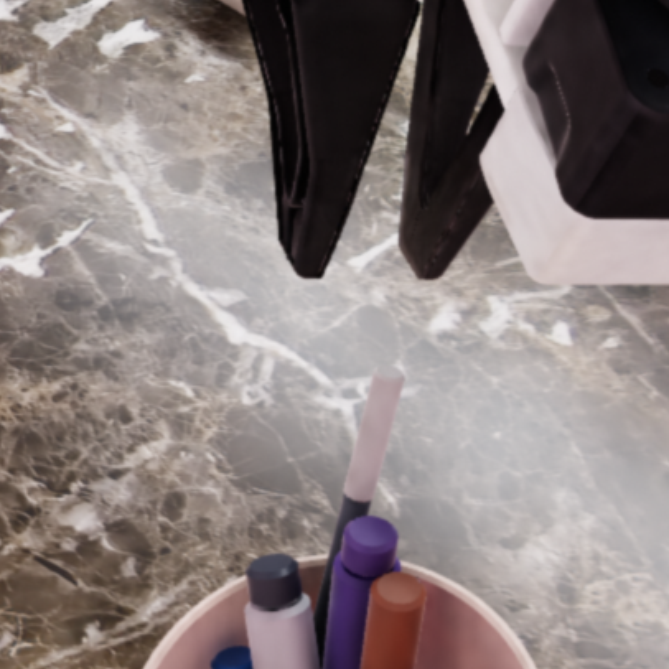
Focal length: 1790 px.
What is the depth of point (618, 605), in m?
0.53
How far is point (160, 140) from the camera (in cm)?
65.5
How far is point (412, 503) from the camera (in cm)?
55.5
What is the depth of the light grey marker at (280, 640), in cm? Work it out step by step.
Actual span ≈ 1.5 cm
Edge pixels: (248, 645), (316, 636)
Span in pixels = √((316 - 248)² + (645 - 636)²) = 69 px
Distance from the camera = focal length × actual span / span in pixels = 1790 × 1.5 / 69 = 38.9 cm
